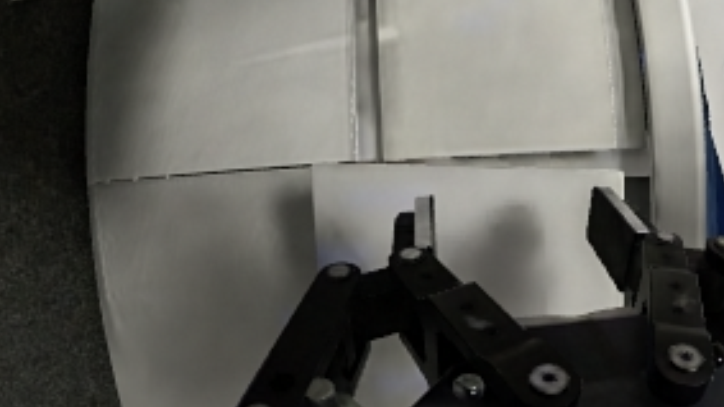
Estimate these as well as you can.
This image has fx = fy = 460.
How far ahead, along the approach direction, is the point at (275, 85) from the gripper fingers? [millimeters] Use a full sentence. The axial distance from the jaws to the point at (275, 85) is 261 mm.
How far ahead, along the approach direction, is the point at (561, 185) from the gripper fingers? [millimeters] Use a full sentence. The axial distance from the jaws to the point at (561, 185) is 32 mm.
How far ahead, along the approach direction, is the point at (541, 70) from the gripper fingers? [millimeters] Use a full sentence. The axial distance from the jaws to the point at (541, 70) is 163 mm.
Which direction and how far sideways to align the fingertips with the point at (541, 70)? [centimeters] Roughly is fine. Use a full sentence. The side-to-side move that centers the gripper on the point at (541, 70) is 5 cm right.
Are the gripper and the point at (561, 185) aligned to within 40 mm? Yes.
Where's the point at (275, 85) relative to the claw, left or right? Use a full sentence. To grasp the point at (275, 85), the jaws have to slide left.
